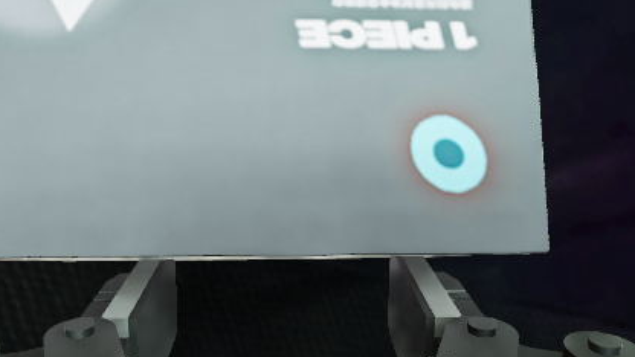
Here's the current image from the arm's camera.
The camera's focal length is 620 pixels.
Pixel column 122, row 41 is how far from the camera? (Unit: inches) About 4 inches
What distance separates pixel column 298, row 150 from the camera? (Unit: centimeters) About 11 centimeters
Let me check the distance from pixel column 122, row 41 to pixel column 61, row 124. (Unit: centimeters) About 2 centimeters
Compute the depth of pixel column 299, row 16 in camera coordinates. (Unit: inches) About 4 inches
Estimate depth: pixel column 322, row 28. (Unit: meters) About 0.11 meters
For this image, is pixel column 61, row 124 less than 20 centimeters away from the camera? Yes
